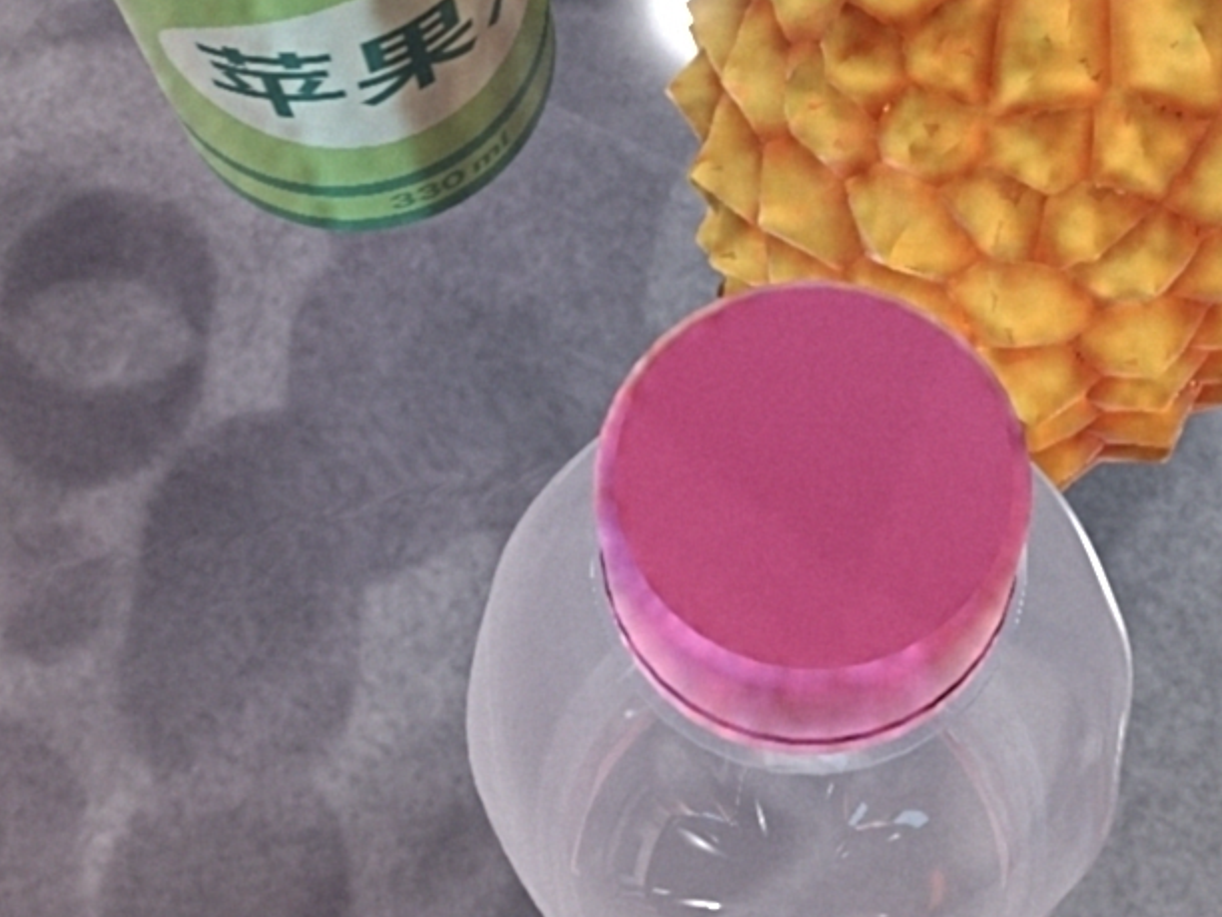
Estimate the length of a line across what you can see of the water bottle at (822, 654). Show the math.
True size: about 5.8 cm
Endpoints: (475, 654), (1129, 654)
Size in the image = 1129 - 475 = 654 px
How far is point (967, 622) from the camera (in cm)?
15.6
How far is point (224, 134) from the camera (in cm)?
37.0
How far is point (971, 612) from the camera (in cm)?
15.6
